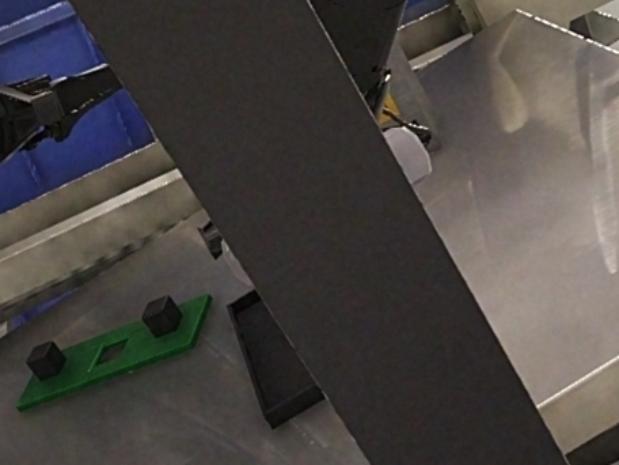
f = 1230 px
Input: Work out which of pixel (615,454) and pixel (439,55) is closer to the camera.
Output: pixel (439,55)
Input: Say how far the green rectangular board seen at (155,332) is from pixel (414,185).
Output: 49.2cm
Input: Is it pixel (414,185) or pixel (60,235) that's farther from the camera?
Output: pixel (60,235)
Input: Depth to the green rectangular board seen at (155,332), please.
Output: 94.3cm
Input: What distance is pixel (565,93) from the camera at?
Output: 95.8cm
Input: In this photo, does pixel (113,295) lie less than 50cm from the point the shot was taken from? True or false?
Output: false
